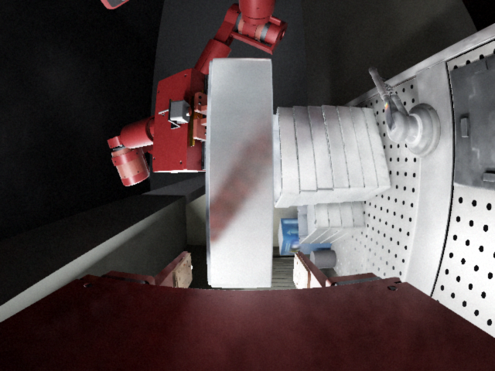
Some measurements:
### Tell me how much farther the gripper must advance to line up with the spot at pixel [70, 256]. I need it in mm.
Estimated 201 millimetres.

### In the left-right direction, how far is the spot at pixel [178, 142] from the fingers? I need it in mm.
Something like 87 millimetres left.

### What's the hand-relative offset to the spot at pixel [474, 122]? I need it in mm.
379 millimetres right, 163 millimetres up and 87 millimetres forward in the hand's frame.

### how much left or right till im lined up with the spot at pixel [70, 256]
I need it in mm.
Around 355 millimetres left.

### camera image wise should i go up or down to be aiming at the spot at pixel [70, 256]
That's a move down.

